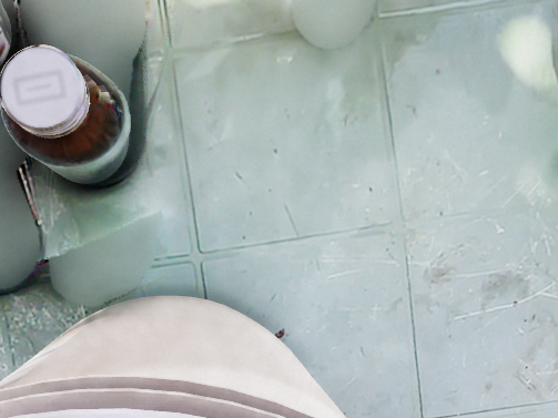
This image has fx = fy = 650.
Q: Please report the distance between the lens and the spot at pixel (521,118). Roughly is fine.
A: 15in
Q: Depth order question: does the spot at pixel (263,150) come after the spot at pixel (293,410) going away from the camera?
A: yes
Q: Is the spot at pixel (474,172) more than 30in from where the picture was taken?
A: no
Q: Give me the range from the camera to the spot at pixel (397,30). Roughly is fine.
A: 15in
